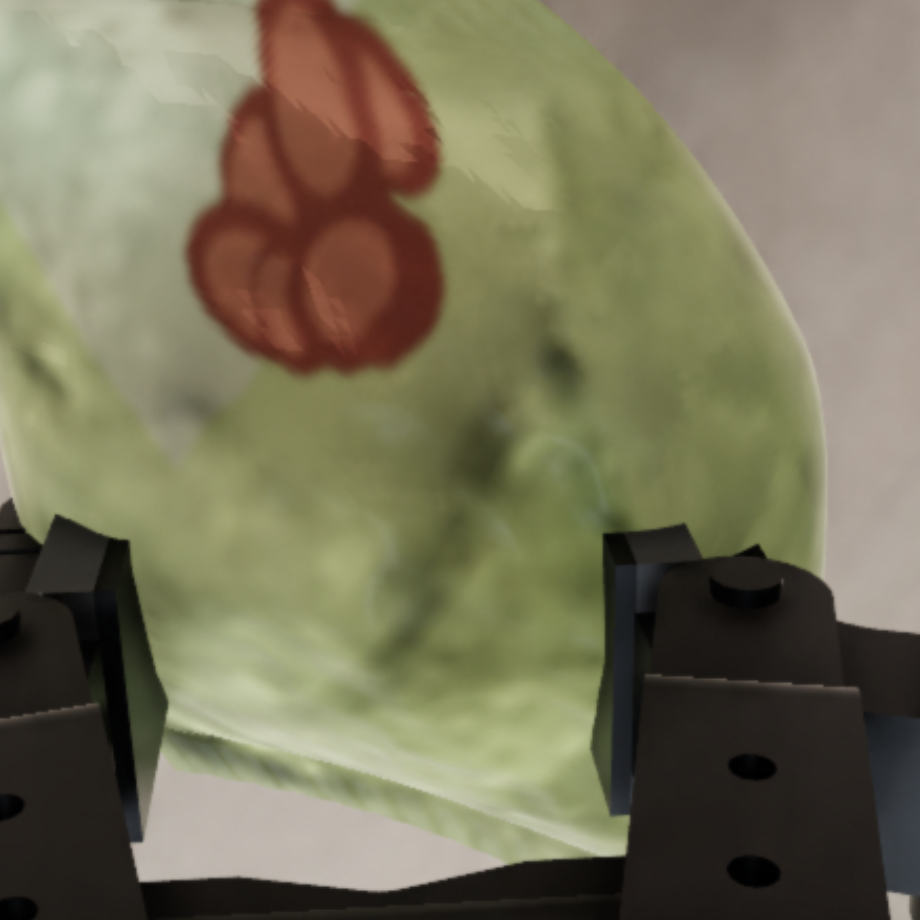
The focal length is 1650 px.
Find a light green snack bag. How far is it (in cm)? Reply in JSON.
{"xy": [377, 343], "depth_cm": 12.2}
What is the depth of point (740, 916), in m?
0.07
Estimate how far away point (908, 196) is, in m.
0.22
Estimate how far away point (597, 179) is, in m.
0.13
